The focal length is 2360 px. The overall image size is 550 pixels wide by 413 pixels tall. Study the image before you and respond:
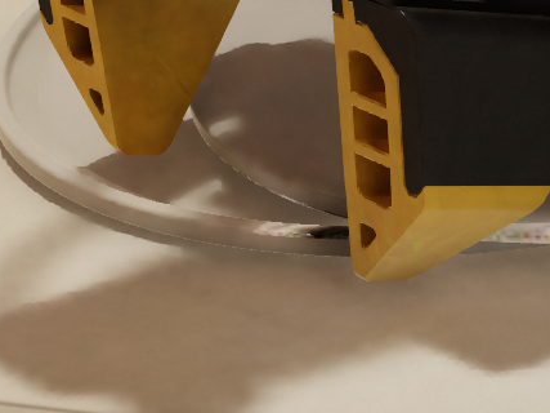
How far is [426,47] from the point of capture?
44.8 cm

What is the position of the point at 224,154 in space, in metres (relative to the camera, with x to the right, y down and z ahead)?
(-0.012, -0.012, 0.551)

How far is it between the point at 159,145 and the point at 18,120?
0.053 meters

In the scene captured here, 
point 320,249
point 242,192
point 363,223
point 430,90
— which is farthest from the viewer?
point 242,192

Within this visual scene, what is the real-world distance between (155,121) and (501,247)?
9.8 centimetres

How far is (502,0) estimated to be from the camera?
466mm

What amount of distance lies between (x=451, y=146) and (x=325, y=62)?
125 millimetres

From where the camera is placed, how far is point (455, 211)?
0.470 metres

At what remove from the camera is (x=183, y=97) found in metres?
0.566

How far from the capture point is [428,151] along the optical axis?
45.8 centimetres

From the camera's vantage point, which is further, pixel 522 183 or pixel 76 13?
pixel 76 13

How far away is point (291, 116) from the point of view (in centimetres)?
55.6

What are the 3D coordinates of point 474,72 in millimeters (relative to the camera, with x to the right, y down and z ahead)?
(39, -26, 458)

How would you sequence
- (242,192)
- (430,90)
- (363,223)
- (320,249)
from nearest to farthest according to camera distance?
(430,90) → (363,223) → (320,249) → (242,192)

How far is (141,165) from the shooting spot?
1.885 ft

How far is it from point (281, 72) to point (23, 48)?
9.6 cm

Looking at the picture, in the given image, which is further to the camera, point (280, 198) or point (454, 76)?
point (280, 198)

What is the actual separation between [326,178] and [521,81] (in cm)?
7.1

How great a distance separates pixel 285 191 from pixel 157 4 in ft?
0.188

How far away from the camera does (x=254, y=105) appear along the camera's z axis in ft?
1.854

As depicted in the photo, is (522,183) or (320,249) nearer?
(522,183)

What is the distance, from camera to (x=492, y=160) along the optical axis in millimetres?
470

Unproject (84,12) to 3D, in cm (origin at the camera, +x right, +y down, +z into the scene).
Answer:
(-4.4, -4.5, 55.0)
